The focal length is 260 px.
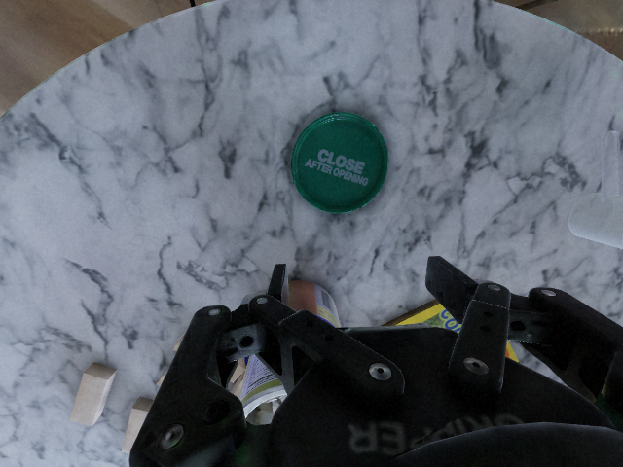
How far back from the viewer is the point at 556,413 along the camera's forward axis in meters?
0.060

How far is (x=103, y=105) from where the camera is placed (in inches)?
8.25

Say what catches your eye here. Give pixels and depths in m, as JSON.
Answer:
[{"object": "white scooper", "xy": [601, 212], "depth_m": 0.229}, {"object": "green lid", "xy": [321, 178], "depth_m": 0.230}]

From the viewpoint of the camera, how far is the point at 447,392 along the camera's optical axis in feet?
0.218

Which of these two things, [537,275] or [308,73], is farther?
[537,275]

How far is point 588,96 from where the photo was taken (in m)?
0.223

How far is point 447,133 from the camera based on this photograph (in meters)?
0.227

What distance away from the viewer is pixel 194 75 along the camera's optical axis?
206mm

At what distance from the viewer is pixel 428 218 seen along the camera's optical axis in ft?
0.821

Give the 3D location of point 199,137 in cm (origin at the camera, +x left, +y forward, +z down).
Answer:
(9.7, 22.0, -8.2)

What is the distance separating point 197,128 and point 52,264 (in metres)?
0.198

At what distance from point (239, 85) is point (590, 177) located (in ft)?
1.097

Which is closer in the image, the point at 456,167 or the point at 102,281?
the point at 456,167

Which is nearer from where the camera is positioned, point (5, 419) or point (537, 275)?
point (537, 275)

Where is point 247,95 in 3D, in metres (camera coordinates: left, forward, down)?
(0.053, 0.212, -0.114)

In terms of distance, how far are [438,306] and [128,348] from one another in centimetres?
34.1

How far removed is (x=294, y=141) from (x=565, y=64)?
0.773 ft

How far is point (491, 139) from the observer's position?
0.230m
